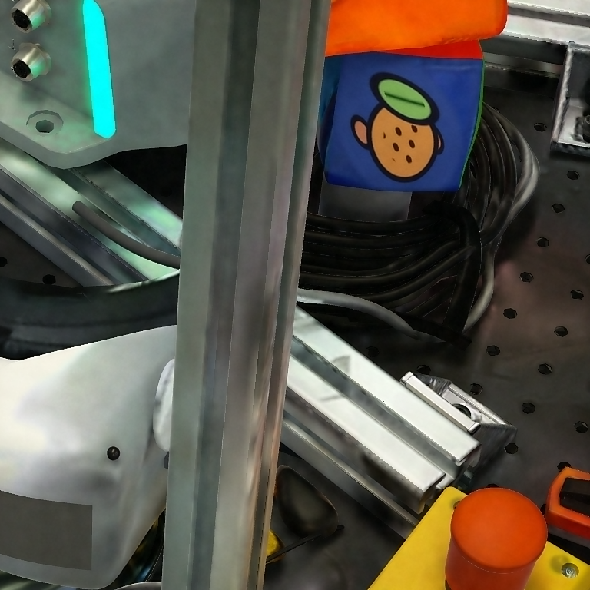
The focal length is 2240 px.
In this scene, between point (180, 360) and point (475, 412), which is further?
point (475, 412)

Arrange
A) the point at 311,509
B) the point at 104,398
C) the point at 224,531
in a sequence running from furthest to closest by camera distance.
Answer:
1. the point at 311,509
2. the point at 104,398
3. the point at 224,531

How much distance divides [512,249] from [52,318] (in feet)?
0.916

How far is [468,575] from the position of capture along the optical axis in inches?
34.12

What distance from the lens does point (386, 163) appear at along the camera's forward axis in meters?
0.978

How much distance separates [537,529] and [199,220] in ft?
0.880

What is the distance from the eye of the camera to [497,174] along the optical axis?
1076 mm

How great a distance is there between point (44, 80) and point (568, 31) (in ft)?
0.897

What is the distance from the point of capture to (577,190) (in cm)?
111.1

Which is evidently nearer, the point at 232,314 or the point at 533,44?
the point at 232,314

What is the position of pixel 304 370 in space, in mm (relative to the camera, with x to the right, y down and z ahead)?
(4, 33, 968)

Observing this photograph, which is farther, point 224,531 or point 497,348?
point 497,348

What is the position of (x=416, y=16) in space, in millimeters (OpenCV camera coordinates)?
(52, -118, 951)

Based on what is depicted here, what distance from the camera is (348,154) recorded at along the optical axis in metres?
0.978

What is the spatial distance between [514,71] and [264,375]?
1.576 ft

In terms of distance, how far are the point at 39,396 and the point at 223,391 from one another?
6.00 inches

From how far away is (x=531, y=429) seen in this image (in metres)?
1.008

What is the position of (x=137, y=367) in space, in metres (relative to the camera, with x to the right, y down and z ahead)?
(-0.061, 0.028, 0.868)

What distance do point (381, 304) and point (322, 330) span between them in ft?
0.199

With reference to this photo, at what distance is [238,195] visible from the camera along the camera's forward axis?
656 millimetres

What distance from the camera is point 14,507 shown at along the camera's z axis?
860 millimetres

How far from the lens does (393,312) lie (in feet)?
3.314

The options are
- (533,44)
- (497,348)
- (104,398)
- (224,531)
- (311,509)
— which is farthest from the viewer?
(533,44)
